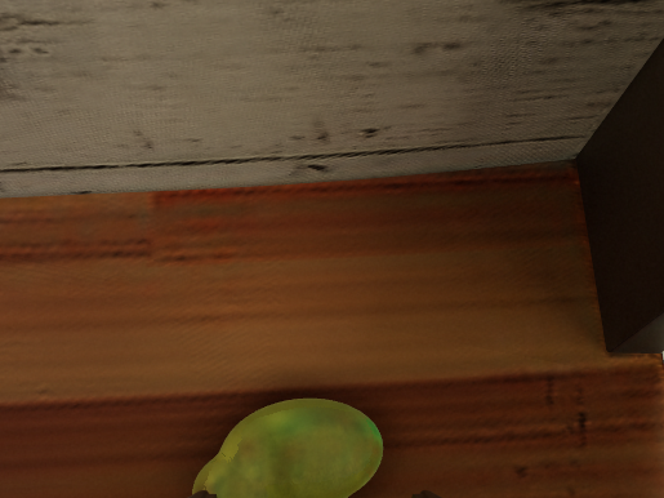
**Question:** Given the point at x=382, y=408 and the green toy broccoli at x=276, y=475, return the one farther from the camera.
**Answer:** the point at x=382, y=408

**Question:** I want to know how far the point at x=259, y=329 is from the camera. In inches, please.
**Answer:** approximately 7.0 inches

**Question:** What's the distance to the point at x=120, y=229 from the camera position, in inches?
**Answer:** approximately 7.2 inches

